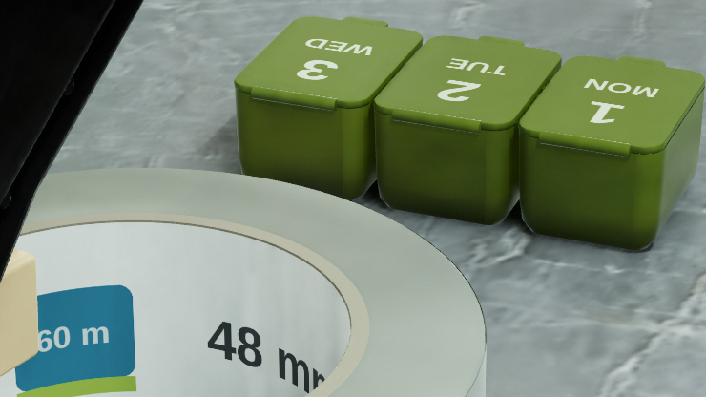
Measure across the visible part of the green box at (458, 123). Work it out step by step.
True size: about 9.4 cm
Edge pixels: (234, 86), (697, 163)
Size in pixels = sqrt((697 - 234)^2 + (163 - 86)^2) = 469 px
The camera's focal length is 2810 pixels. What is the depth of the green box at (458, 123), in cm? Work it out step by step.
Distance = focal length * true size / size in pixels = 2810 * 9.4 / 469 = 56.3 cm
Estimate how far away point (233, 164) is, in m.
0.59
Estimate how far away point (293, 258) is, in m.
0.46
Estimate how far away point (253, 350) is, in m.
0.48
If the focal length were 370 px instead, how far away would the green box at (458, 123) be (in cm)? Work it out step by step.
Distance = focal length * true size / size in pixels = 370 * 9.4 / 469 = 7.4 cm
